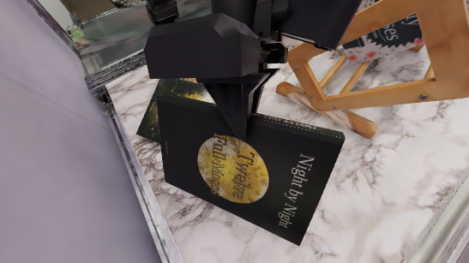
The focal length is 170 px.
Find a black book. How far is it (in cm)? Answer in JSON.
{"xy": [285, 153], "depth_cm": 16.8}
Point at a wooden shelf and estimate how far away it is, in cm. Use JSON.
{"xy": [442, 23], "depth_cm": 17.4}
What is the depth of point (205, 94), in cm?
35.6
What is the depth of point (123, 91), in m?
0.486
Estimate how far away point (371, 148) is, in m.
0.316
